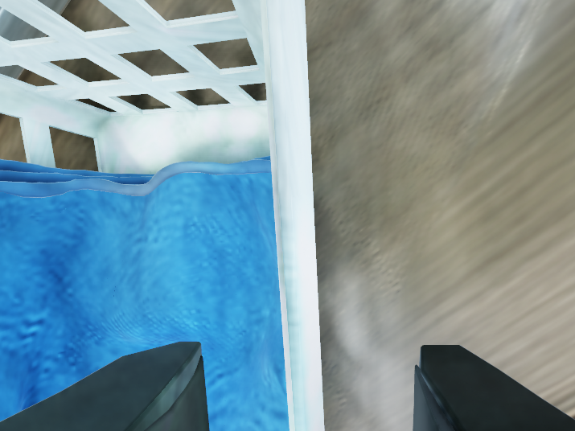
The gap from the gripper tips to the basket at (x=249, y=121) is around 7 cm.
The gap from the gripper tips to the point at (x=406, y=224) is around 5 cm.
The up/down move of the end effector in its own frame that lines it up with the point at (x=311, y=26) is 7 cm up.
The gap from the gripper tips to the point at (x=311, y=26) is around 8 cm.
